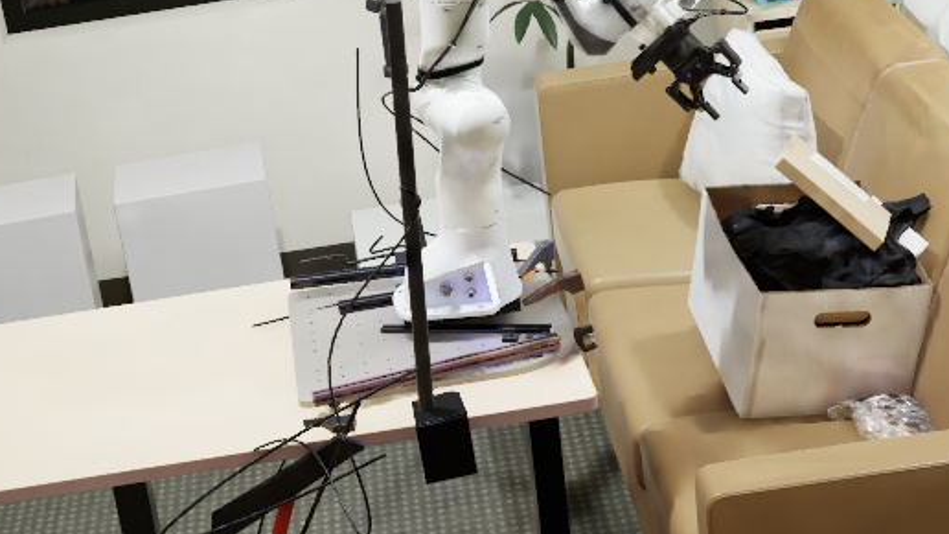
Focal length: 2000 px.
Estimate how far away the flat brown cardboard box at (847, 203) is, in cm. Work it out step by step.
Actual size ≈ 23.8 cm
Endpoints: (783, 149), (885, 235)
Size in the image = sqrt((885 - 783)^2 + (235 - 149)^2) = 133 px
Depth = focal length * actual size / size in the image = 2000 * 23.8 / 133 = 357.9 cm
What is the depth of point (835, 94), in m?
4.200
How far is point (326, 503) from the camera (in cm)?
446.4
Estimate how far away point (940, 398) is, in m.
3.435
